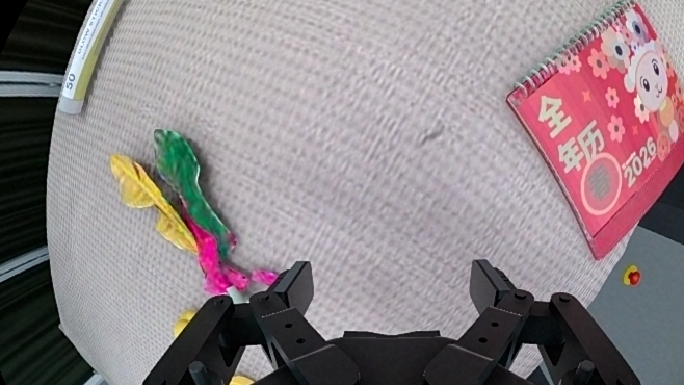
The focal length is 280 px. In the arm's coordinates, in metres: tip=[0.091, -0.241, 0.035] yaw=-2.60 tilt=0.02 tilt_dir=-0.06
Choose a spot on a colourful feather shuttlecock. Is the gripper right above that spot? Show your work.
Colourful feather shuttlecock: at (184, 164)
Where the gripper would land: (392, 237)
Error right in the image ≈ -0.170 m
Error up in the image ≈ 0.064 m
Image right, in the arm's axes = (cos(yaw), sin(yaw)) = (cos(-2.60), sin(-2.60)) = (-0.857, -0.516)
Image up, in the arm's axes = (-sin(yaw), cos(yaw)) = (0.516, -0.857)
Move = error right * image right + error up * image up = -0.170 * (-0.857, -0.516) + 0.064 * (0.516, -0.857) = (0.179, 0.033) m
Goal = tip + move = (0.091, -0.241) + (0.179, 0.033) = (0.270, -0.208) m
Length of the move = sqrt(0.179^2 + 0.033^2) = 0.182 m
Lined up (within 0.02 m)? 0.182 >= 0.02, so no
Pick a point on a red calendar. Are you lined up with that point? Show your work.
Red calendar: at (596, 109)
Where the gripper would land: (392, 237)
Error right in the image ≈ 0.169 m
Error up in the image ≈ 0.106 m
Image right, in the arm's axes = (cos(yaw), sin(yaw)) = (cos(-2.60), sin(-2.60)) = (-0.857, -0.516)
Image up, in the arm's axes = (-sin(yaw), cos(yaw)) = (0.516, -0.857)
Move = error right * image right + error up * image up = 0.169 * (-0.857, -0.516) + 0.106 * (0.516, -0.857) = (-0.090, -0.178) m
Goal = tip + move = (0.091, -0.241) + (-0.090, -0.178) = (0.001, -0.419) m
Length of the move = sqrt((-0.090)^2 + (-0.178)^2) = 0.199 m
Lined up (within 0.02 m)? 0.199 >= 0.02, so no
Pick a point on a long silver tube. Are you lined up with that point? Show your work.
Long silver tube: at (85, 82)
Where the gripper would land: (392, 237)
Error right in the image ≈ -0.364 m
Error up in the image ≈ 0.185 m
Image right, in the arm's axes = (cos(yaw), sin(yaw)) = (cos(-2.60), sin(-2.60)) = (-0.857, -0.516)
Image up, in the arm's axes = (-sin(yaw), cos(yaw)) = (0.516, -0.857)
Move = error right * image right + error up * image up = -0.364 * (-0.857, -0.516) + 0.185 * (0.516, -0.857) = (0.407, 0.029) m
Goal = tip + move = (0.091, -0.241) + (0.407, 0.029) = (0.498, -0.212) m
Length of the move = sqrt(0.407^2 + 0.029^2) = 0.408 m
Lined up (within 0.02 m)? 0.408 >= 0.02, so no
